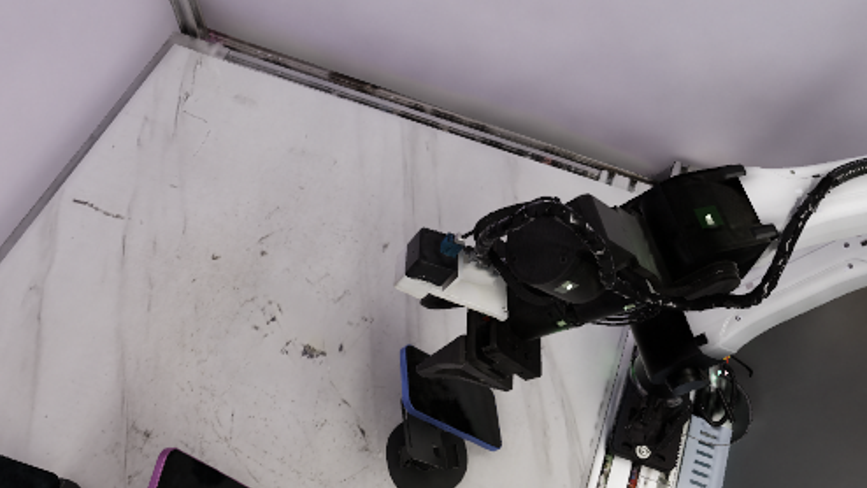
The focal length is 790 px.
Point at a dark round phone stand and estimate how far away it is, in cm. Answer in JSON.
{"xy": [416, 446], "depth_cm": 72.9}
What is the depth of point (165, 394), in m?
0.847
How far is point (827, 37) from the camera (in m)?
0.811
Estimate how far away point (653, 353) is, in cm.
76.0
